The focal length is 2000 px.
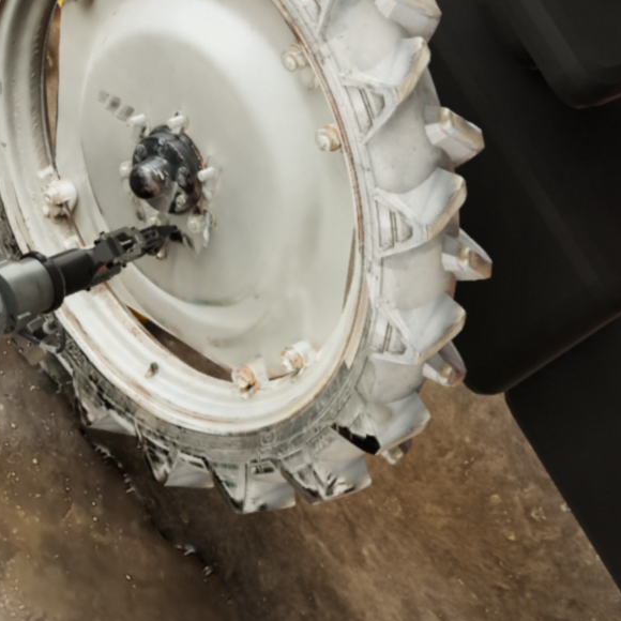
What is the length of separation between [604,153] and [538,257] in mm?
175

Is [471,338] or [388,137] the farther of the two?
[471,338]

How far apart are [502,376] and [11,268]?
2.450 feet

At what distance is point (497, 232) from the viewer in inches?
100.99

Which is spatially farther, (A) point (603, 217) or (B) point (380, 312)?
(A) point (603, 217)

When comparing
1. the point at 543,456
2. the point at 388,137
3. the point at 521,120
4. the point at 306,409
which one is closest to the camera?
the point at 388,137

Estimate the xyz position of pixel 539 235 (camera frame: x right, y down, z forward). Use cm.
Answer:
(28.8, -9.5, 252.0)

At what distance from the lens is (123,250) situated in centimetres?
229.6

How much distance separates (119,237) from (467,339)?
0.569 meters

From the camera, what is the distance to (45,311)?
2.254m

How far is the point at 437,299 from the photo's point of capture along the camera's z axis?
7.194ft

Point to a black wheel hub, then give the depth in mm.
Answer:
(168, 169), 2384 mm

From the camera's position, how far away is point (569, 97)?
2383 mm

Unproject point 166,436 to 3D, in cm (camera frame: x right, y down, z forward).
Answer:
(-18.4, 16.1, 255.1)

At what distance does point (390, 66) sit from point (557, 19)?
0.353m

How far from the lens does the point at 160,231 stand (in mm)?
2343

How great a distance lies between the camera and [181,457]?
100.30 inches

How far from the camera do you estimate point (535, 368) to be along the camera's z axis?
2.642 meters

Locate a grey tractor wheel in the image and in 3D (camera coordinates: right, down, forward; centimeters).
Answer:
(408, 275), at (10.6, -3.8, 216.8)
